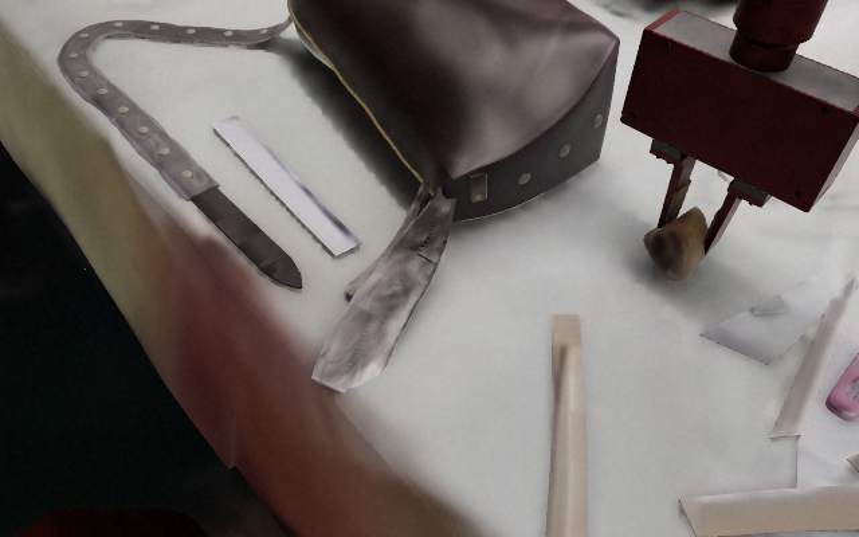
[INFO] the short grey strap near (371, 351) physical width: 4.0 cm
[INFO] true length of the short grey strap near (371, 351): 16.7 cm
